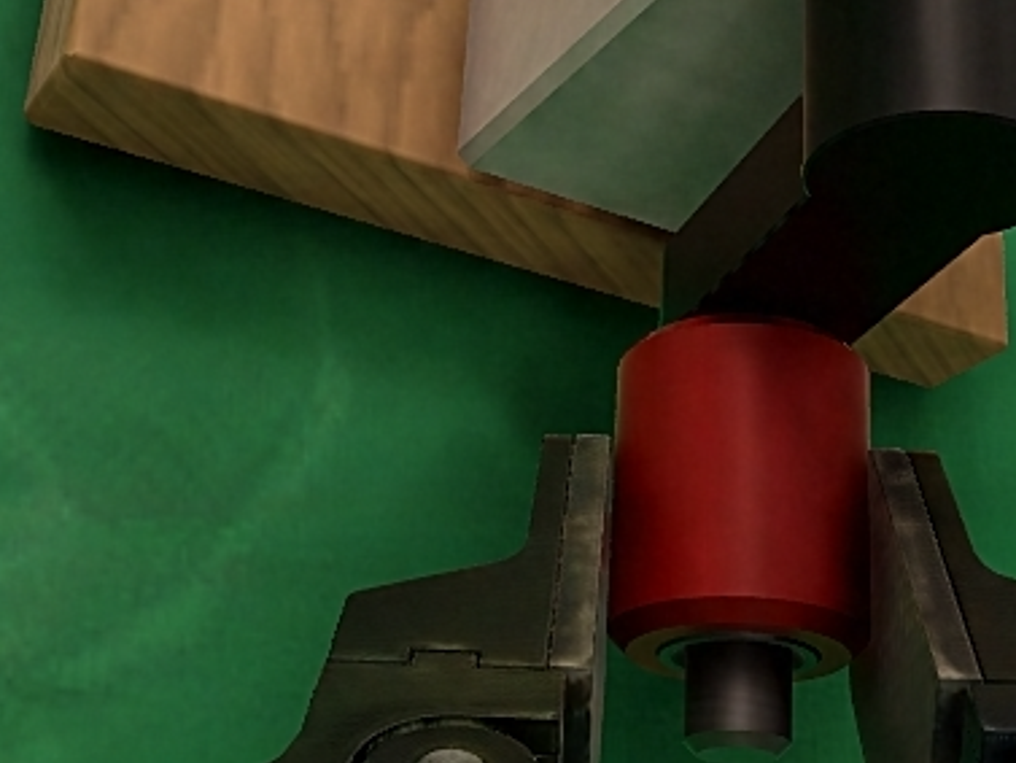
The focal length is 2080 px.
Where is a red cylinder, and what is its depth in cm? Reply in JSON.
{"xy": [723, 505], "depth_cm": 15.1}
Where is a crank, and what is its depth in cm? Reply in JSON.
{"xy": [917, 9], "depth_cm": 13.5}
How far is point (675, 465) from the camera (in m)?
0.154
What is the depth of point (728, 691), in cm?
15.1
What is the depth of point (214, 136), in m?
0.173
